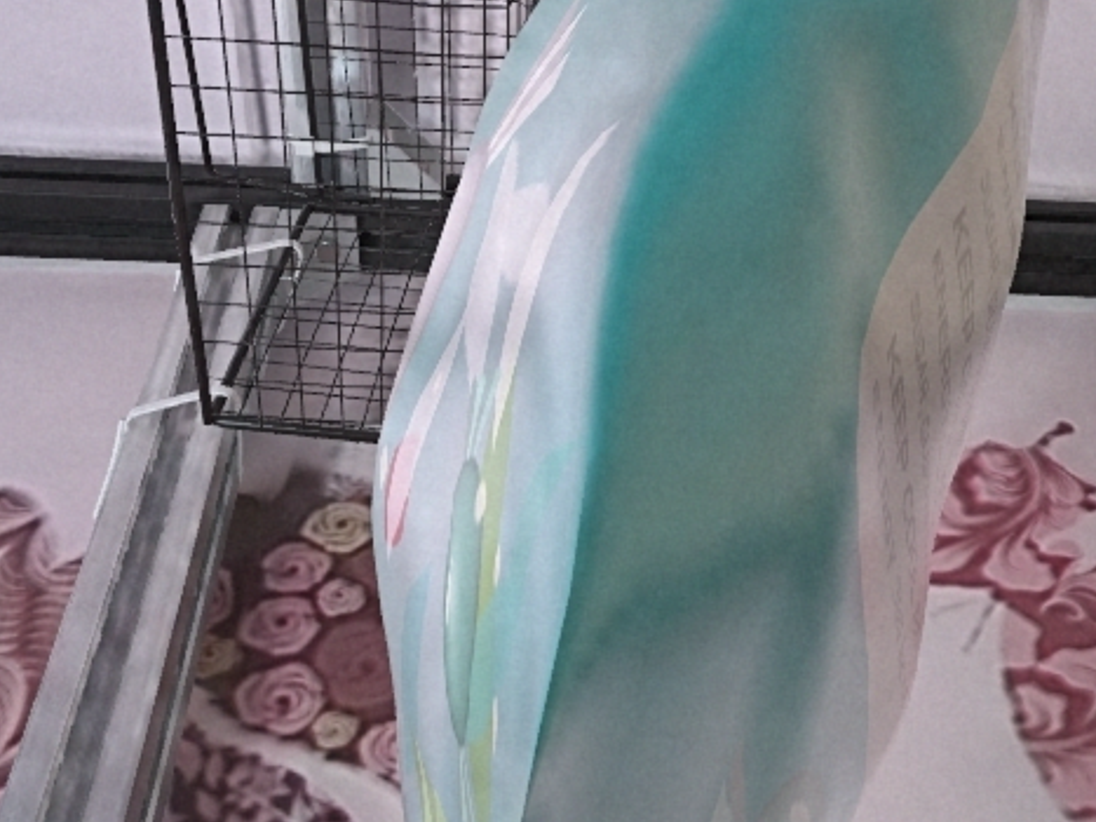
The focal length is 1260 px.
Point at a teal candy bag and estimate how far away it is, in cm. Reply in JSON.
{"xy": [787, 95], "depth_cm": 5.0}
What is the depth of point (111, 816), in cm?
29.2
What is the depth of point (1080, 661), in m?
0.40
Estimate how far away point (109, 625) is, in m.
0.34
